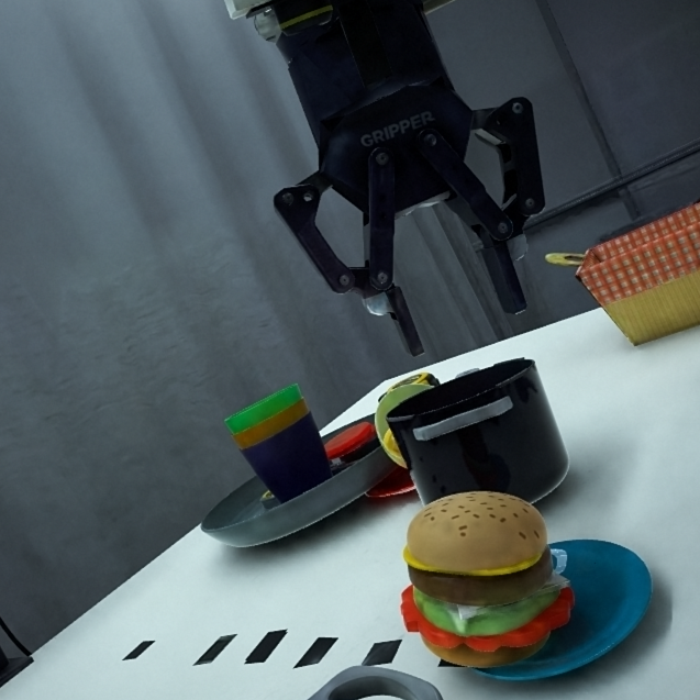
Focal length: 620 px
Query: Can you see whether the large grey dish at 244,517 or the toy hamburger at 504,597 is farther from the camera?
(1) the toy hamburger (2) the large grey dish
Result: 2
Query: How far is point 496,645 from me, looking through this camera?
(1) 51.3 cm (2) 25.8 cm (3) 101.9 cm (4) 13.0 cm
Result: 2
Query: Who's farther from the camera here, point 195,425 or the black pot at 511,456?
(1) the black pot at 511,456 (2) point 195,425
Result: 2
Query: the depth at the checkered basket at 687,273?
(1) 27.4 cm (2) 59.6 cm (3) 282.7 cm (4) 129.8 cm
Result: 2
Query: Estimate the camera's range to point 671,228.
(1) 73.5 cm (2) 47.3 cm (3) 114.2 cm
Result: 1
